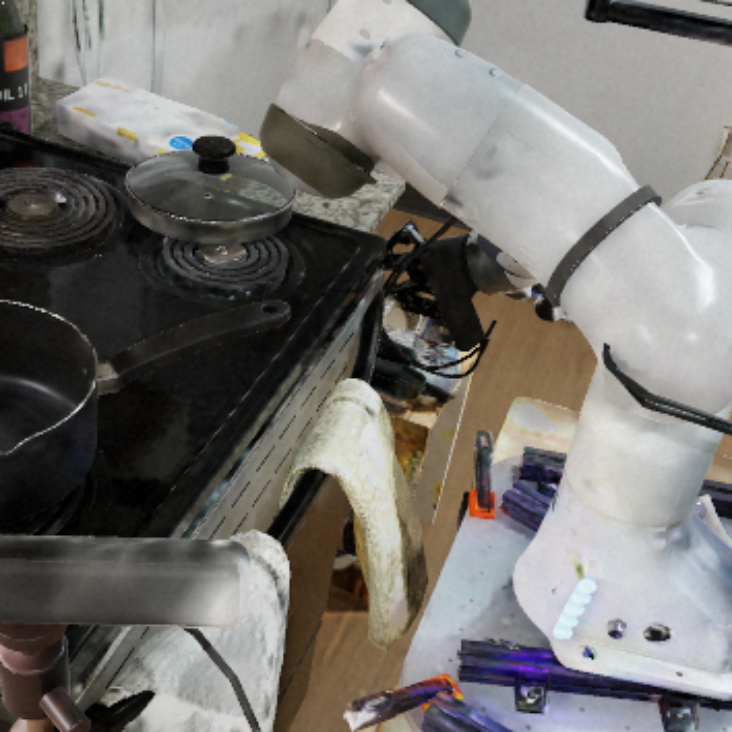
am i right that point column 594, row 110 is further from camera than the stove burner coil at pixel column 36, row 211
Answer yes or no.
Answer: Yes
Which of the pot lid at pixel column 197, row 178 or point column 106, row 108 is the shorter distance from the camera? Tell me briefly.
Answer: The pot lid at pixel column 197, row 178 is nearer.
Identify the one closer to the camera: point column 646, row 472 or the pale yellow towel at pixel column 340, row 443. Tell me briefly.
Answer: Point column 646, row 472 is nearer the lens.
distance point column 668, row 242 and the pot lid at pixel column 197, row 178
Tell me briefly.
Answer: Looks like 657mm.
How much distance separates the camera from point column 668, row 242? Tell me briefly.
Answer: Around 794mm.
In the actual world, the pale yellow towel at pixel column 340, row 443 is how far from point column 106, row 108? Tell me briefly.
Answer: Approximately 699mm.
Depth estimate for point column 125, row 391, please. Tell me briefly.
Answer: Maybe 1063mm.
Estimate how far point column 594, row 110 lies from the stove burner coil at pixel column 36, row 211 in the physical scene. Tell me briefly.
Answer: About 2044mm, straight-line.
